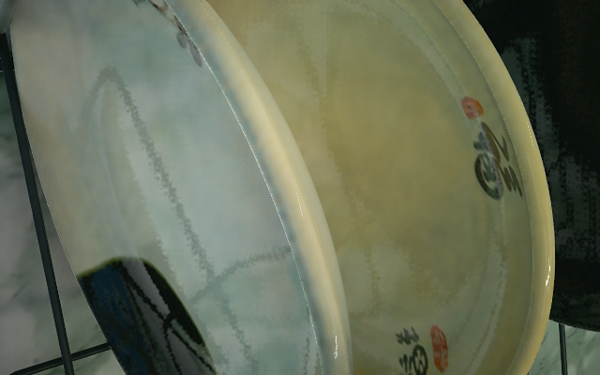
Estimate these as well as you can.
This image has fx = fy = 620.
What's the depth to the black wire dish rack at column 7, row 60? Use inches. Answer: Around 7.4 in.
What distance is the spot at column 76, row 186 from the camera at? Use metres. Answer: Around 0.205 m.
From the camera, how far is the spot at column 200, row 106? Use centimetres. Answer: Looks like 13.2 cm.
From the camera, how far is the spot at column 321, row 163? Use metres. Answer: Approximately 0.194 m.
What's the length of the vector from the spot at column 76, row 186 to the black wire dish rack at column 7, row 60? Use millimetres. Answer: About 45 mm.
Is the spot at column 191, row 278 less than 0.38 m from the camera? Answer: Yes
